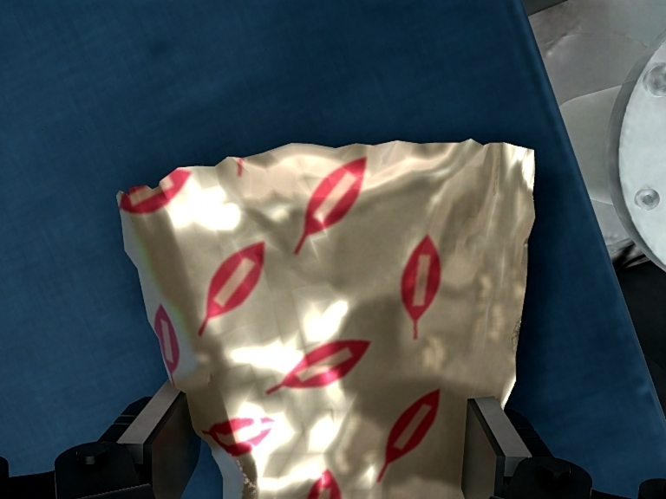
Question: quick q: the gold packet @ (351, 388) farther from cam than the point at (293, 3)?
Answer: no

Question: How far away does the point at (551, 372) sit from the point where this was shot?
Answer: 0.153 m

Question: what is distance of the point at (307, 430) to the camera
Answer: 0.124 m

